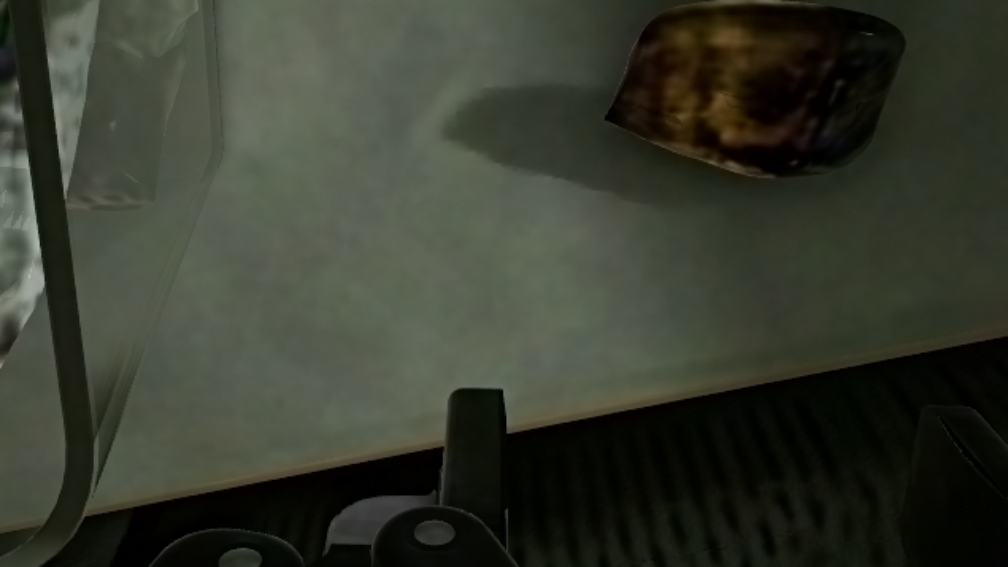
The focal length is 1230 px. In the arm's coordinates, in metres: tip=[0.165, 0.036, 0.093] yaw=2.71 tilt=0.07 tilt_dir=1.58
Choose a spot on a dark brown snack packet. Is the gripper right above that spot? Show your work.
Dark brown snack packet: pixel (815, 77)
Going straight down, the gripper lands at: (605, 161)
Error right in the picture ≈ 0.035 m
Error up in the picture ≈ 0.029 m
Picture right, in the arm's axes = (cos(yaw), sin(yaw)) = (cos(2.71), sin(2.71)) = (-0.908, 0.418)
Picture up, in the arm's axes = (-sin(yaw), cos(yaw)) = (-0.418, -0.908)
Move = error right * picture right + error up * picture up = 0.035 * (-0.908, 0.418) + 0.029 * (-0.418, -0.908) = (-0.044, -0.012) m
New position = tip + move = (0.165, 0.036) + (-0.044, -0.012) = (0.121, 0.024) m
Distance to move = sqrt((-0.044)^2 + (-0.012)^2) = 0.046 m
Lined up (within 0.02 m)? 0.046 >= 0.02, so no
